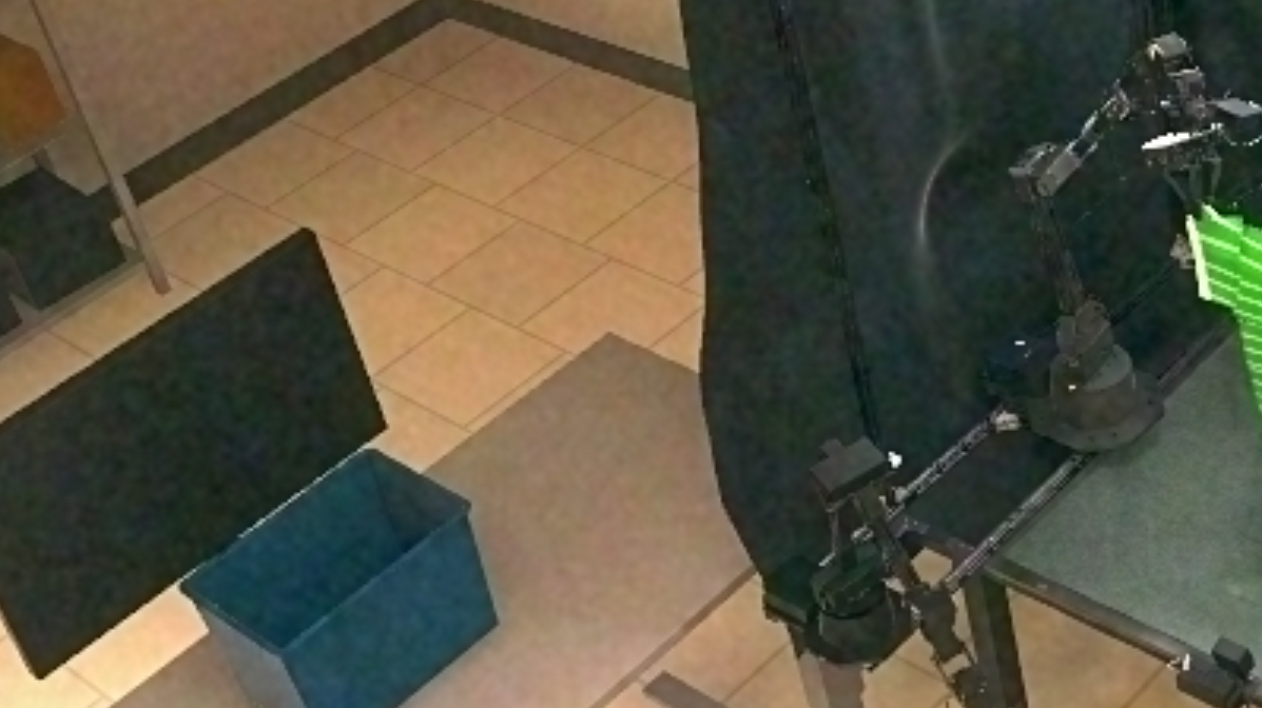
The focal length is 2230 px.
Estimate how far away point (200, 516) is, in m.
3.246
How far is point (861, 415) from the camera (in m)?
3.238
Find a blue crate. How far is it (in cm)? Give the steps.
Position in the image: (340, 611)
Edge pixels: (237, 685), (470, 510)
Size in the image = √((470 - 237)² + (685 - 510)²) = 291 px
Actual size ≈ 43.5 cm
Depth = focal length · actual size / size in the image = 2230 · 43.5 / 291 = 333.4 cm
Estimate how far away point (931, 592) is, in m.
2.856
